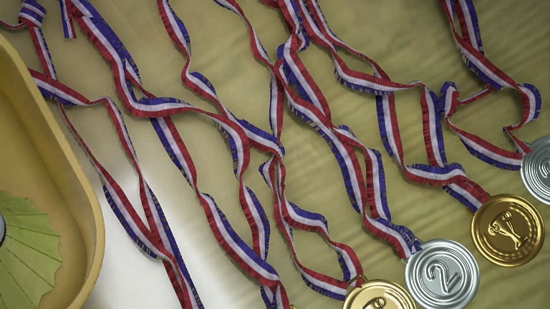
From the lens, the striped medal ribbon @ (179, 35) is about 0.697 m away.
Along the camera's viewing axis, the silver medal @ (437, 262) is 0.672 m out.
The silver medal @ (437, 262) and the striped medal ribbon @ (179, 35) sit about 0.175 m from each other.
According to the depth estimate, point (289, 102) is 0.680 m from the camera.
